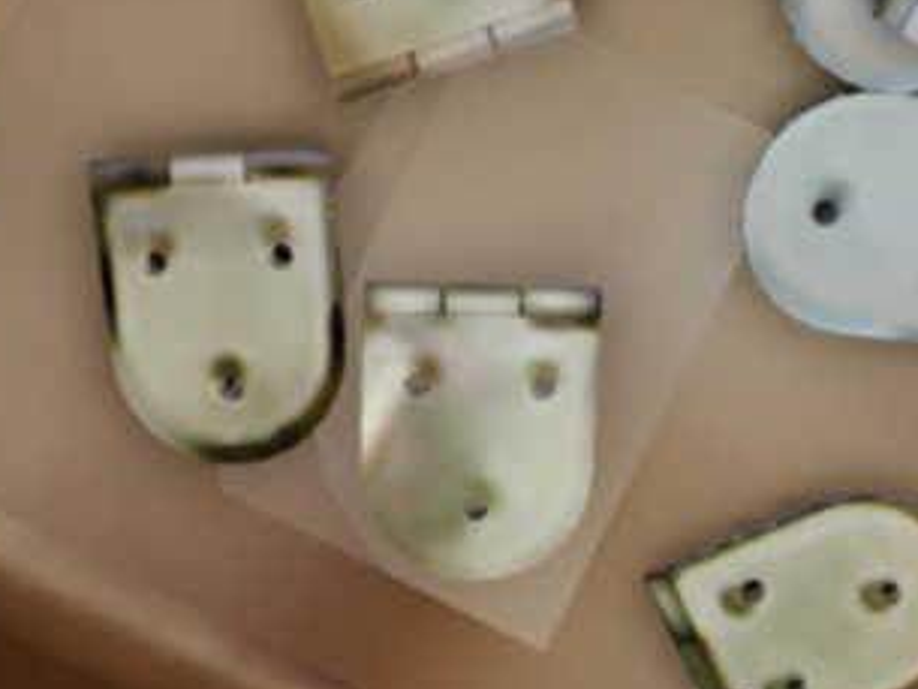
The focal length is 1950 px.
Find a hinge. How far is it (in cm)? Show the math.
Location: (161, 365)
Endpoints: (208, 154), (236, 462)
Size in the image = sqrt((236 - 208)^2 + (462 - 154)^2) = 309 px
Actual size ≈ 4.3 cm
Depth = focal length * actual size / size in the image = 1950 * 4.3 / 309 = 27.1 cm
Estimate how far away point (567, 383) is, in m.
0.27
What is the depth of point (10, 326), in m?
0.28
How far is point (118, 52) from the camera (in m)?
0.26
